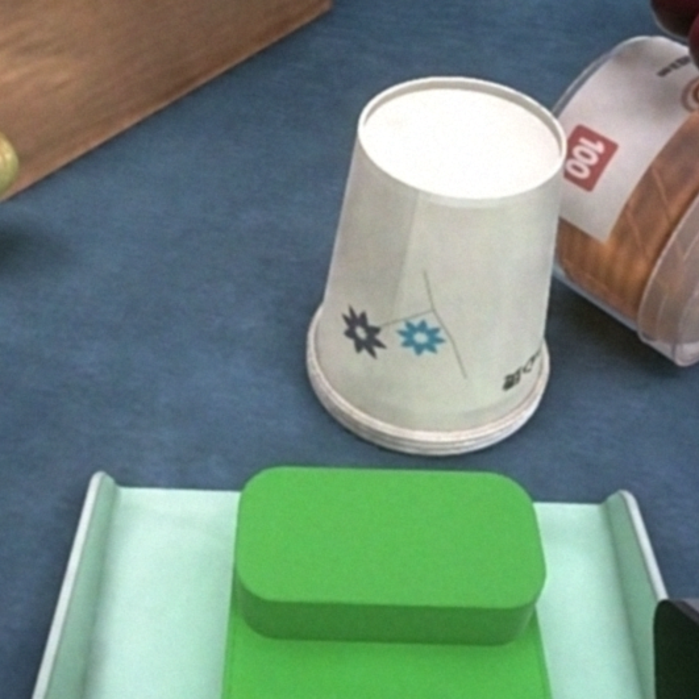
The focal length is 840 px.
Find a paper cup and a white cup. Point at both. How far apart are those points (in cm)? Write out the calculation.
Paper cup: pixel (420, 450), depth ≈ 23.8 cm
White cup: pixel (470, 165), depth ≈ 20.1 cm
Difference across the image ≈ 7.8 cm
Depth difference = 23.8 − 20.1 = 3.7 cm
Total distance = √(difference across the image² + depth difference²) = √(7.8² + 3.7²) = 8.6 cm
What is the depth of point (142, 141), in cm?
35.2
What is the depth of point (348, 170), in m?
0.339
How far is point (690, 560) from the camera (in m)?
0.219
